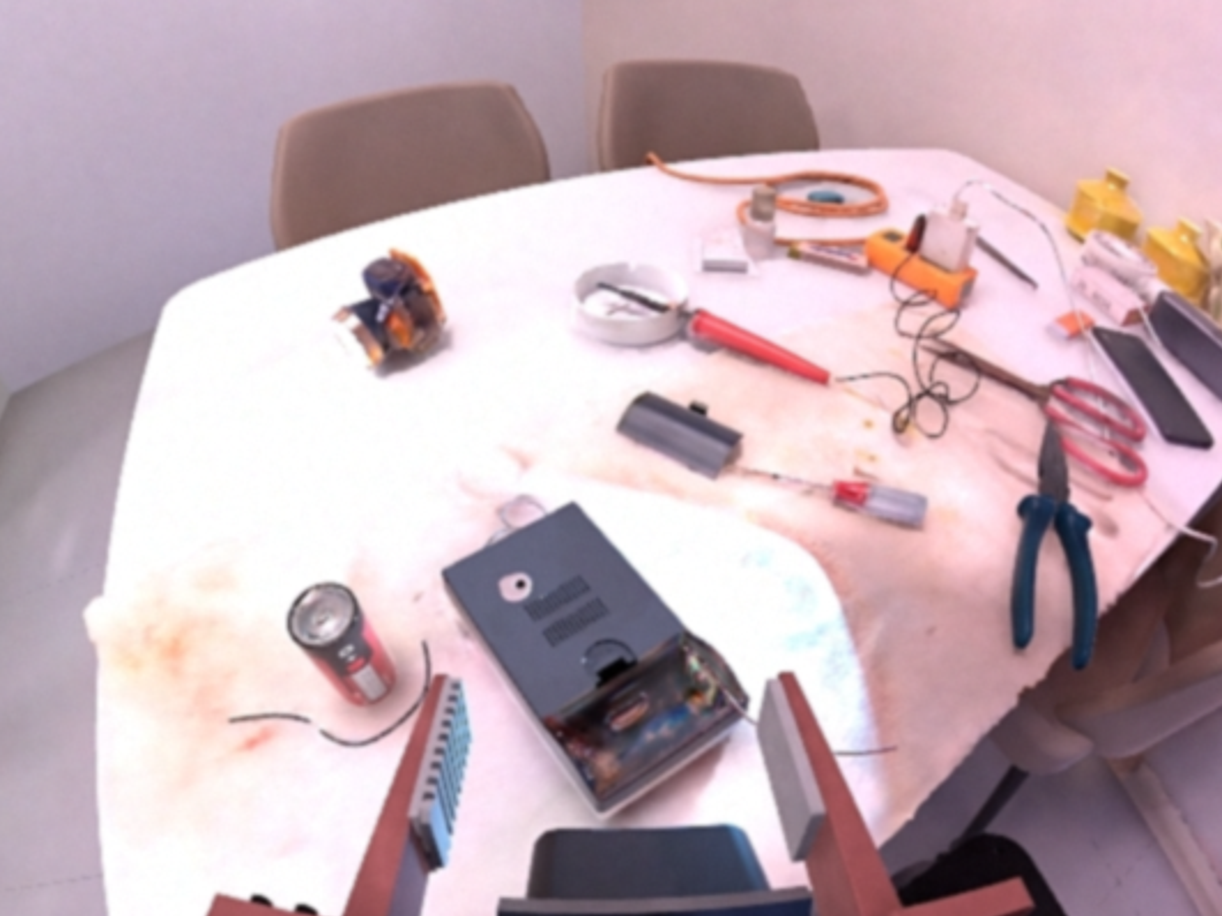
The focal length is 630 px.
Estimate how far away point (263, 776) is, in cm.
24.0
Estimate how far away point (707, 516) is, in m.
0.34
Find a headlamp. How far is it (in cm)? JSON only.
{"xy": [406, 300], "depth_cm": 41.3}
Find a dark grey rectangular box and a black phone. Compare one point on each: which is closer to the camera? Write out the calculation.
Dark grey rectangular box: at (528, 585), depth ~ 26.9 cm
Black phone: at (1133, 350), depth ~ 44.5 cm
Depths: 26.9 < 44.5
Closer to the camera: dark grey rectangular box
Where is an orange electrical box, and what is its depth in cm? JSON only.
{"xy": [930, 277], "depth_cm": 48.7}
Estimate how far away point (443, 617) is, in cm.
29.8
